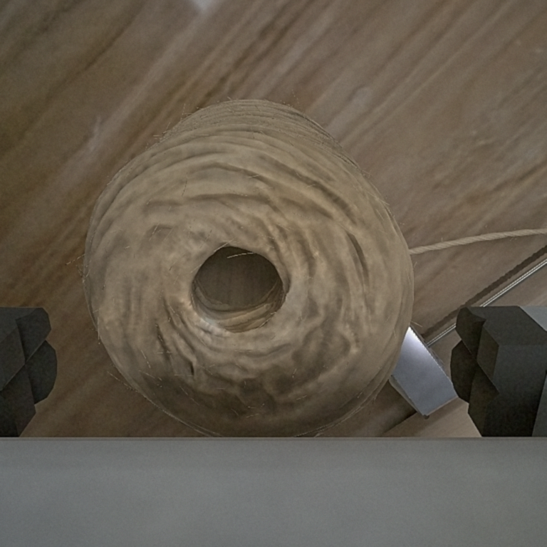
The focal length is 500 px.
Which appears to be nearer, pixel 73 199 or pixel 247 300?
pixel 247 300

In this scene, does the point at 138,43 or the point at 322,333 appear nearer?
the point at 322,333

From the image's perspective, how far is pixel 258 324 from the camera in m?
0.100

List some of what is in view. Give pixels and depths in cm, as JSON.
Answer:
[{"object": "brown thread spool", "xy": [255, 237], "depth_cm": 8.8}]

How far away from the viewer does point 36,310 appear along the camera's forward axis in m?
0.090

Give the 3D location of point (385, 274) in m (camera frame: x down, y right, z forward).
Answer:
(0.000, 0.021, 0.092)

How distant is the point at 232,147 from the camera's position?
0.083 metres

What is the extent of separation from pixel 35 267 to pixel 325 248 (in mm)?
160

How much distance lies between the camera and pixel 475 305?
215 mm

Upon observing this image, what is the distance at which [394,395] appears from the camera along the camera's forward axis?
0.764ft

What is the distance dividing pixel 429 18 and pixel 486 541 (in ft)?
0.585

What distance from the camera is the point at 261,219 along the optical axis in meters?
0.087

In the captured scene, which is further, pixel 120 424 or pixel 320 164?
pixel 120 424

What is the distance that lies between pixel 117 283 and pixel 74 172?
0.394 ft

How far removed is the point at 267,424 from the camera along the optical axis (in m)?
0.099

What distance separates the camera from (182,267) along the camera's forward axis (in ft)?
0.292

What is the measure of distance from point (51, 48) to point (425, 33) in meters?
0.131

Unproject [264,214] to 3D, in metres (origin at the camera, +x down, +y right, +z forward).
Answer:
(-0.010, -0.002, 0.087)
